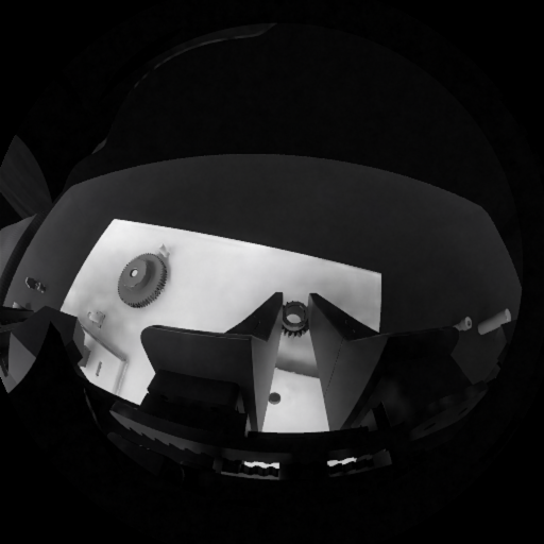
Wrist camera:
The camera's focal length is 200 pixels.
Which is closest to the camera between the large gray gear at (148, 272) and the small gear at (293, 307)? the small gear
What's the depth to the surface at (172, 442)? 1.1 inches
Is the cylinder peg at (493, 320) out past 2 inches from the camera? yes
How far does the surface at (290, 206) lie from the point of view of this shot? 9.6 inches
